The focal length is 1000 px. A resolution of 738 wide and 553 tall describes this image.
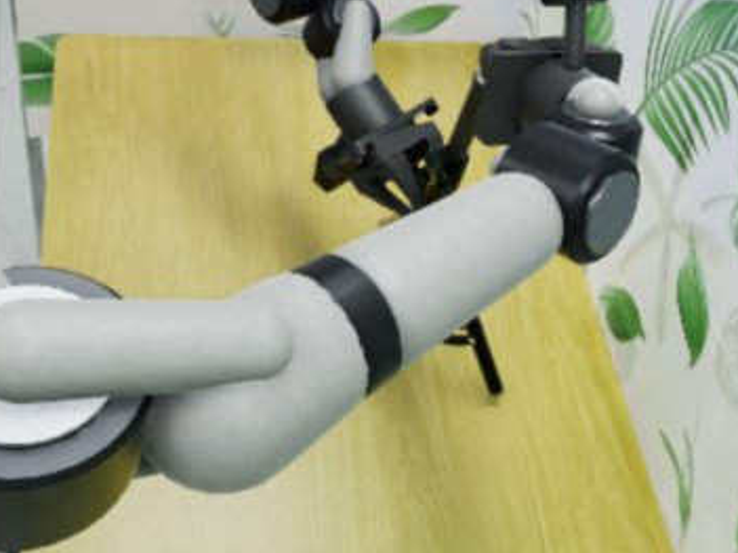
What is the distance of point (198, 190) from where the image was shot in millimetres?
1143

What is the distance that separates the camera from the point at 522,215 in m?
0.472

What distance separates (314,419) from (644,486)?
0.718 m

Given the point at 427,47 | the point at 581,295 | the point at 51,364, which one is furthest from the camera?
the point at 427,47

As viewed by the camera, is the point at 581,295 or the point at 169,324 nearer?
the point at 169,324

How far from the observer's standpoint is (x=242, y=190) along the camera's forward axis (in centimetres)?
115.4

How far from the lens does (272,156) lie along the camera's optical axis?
1191mm

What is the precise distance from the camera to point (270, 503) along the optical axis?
3.122 feet

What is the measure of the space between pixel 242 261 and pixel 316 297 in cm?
70.1

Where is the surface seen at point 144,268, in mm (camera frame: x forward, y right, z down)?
(1073, -233, -10)

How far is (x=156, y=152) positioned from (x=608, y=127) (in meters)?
0.727

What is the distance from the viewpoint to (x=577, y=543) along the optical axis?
0.978 metres

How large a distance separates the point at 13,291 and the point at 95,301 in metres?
0.036

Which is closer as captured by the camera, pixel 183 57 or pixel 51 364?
pixel 51 364

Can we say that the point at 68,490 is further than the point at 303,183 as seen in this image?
No

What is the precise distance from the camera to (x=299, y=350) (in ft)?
1.285

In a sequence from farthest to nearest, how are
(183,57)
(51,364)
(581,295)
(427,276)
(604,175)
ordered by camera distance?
1. (183,57)
2. (581,295)
3. (604,175)
4. (427,276)
5. (51,364)

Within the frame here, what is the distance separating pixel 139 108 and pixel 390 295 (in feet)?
2.779

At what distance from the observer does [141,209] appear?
111.5 centimetres

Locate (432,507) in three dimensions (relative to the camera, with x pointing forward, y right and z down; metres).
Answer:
(0.975, 0.062, 0.221)

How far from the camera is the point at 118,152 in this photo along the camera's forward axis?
3.785 ft

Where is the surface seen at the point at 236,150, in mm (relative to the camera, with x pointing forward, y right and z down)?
(1187, -155, -149)

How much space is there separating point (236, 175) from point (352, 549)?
452 millimetres
